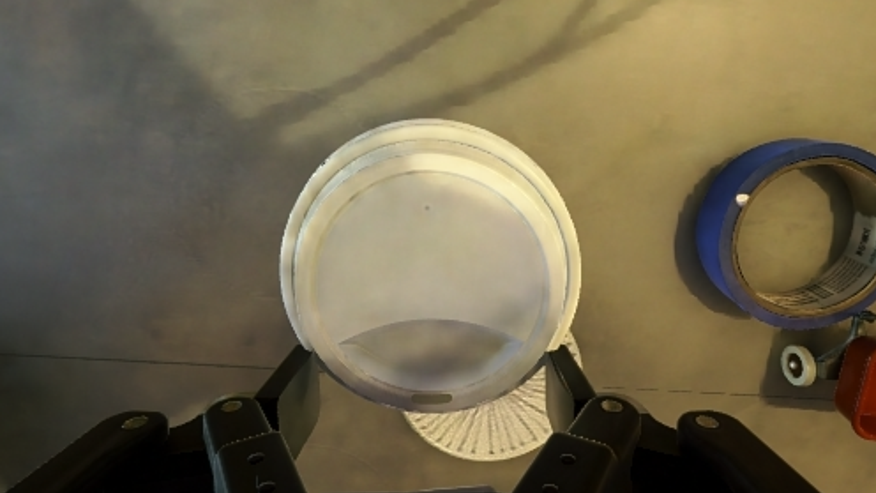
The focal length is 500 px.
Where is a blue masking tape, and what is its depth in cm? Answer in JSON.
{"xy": [717, 248], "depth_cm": 24.3}
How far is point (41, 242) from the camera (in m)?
0.268
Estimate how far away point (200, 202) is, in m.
0.264
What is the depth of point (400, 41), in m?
0.248
